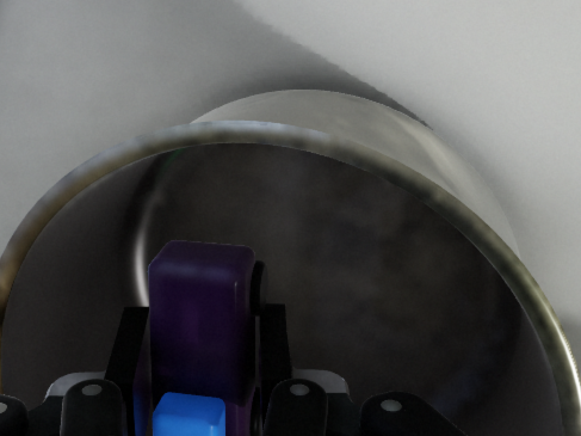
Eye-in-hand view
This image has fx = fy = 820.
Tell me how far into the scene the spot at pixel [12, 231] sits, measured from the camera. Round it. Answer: Close to 31 cm.
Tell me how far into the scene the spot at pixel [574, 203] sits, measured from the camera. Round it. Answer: Close to 26 cm.
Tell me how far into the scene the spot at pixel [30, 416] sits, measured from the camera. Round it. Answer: Close to 17 cm.
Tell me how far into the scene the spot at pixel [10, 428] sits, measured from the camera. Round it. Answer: Close to 16 cm.
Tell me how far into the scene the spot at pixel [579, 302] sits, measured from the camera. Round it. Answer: Close to 27 cm.
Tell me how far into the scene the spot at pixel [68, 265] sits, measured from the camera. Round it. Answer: Close to 25 cm.
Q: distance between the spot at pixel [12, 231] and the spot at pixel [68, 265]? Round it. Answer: 7 cm
